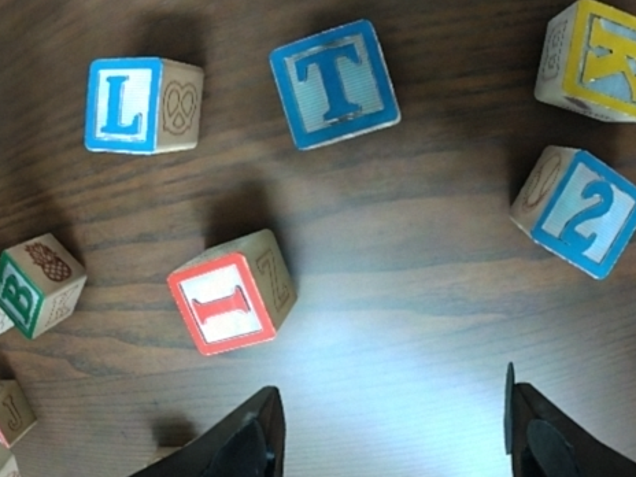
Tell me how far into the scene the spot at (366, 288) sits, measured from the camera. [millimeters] It's 160 mm away.
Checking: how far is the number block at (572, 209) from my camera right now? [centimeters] It's about 11.0 cm away.
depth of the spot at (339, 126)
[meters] About 0.118 m.
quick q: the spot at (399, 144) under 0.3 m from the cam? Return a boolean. true
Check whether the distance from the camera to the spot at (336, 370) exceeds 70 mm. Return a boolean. true
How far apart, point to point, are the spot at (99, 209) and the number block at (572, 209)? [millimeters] It comes to 179 mm.
